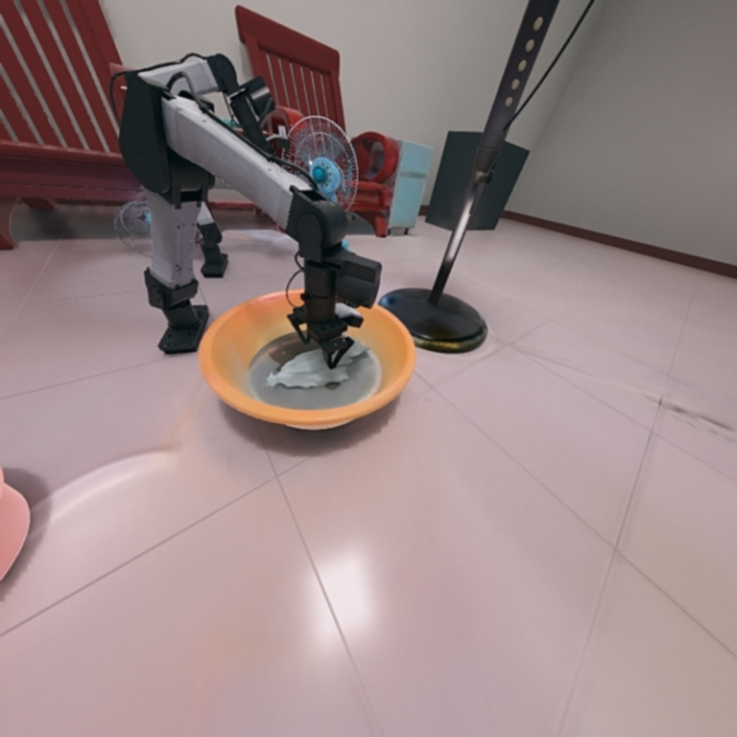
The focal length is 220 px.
Which is further into the scene, the pale blue cabinet at (406, 200) or the small blue electric fan at (322, 167)? Answer in a sentence. Between the pale blue cabinet at (406, 200) and the small blue electric fan at (322, 167), the object deeper in the scene is the pale blue cabinet.
What's the distance between the grey cloth at (315, 375) and the pale blue cabinet at (406, 200)? Round it. Answer in a sentence. The estimated distance from the pale blue cabinet at (406, 200) to the grey cloth at (315, 375) is 173 cm.
What's the distance to the point at (474, 335) from the camera position? Round it. Answer in a sentence. The camera's distance to the point at (474, 335) comes out to 70 cm.
